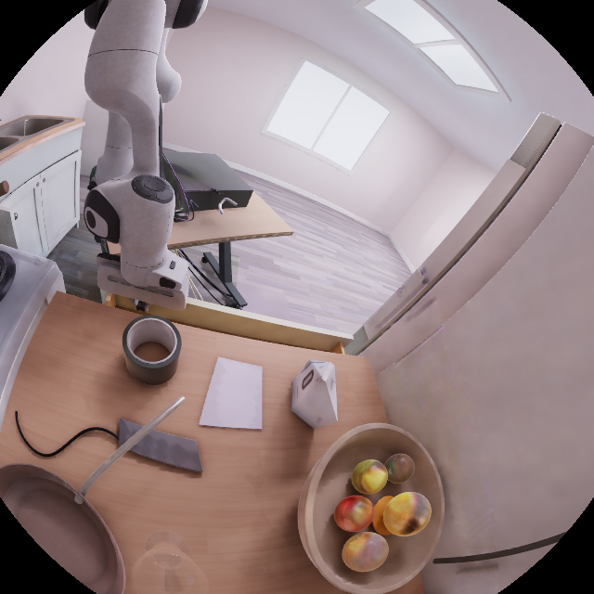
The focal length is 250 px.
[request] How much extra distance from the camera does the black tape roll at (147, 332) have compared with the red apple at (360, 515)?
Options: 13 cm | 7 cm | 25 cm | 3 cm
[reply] 13 cm
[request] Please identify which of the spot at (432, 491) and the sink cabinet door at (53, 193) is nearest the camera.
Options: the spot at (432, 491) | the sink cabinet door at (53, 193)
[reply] the spot at (432, 491)
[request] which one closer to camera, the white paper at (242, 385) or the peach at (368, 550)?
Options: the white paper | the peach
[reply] the peach
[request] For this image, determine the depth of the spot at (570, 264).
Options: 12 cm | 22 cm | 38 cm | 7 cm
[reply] 22 cm
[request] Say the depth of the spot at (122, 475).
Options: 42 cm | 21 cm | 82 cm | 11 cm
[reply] 21 cm
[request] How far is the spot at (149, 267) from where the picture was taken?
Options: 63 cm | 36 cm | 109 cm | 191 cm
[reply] 36 cm
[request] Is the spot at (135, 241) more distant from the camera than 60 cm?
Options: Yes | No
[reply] No
